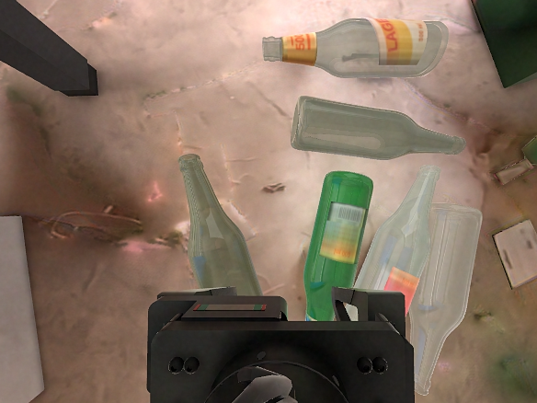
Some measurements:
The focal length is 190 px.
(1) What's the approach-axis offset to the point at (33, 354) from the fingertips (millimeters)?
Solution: I'd say 71 millimeters.
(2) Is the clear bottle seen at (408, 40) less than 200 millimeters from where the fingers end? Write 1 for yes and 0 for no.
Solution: 0
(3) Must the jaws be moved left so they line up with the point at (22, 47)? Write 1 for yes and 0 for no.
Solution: 1
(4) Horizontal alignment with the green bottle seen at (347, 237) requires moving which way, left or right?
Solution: Right, that's it.
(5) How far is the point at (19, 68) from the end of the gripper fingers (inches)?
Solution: About 15.1 inches from the point at (19, 68).
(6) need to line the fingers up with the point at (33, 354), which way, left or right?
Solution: The point at (33, 354)? left.
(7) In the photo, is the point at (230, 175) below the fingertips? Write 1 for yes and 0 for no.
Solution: 0.
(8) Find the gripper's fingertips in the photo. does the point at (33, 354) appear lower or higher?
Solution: The point at (33, 354) is lower in the photo.
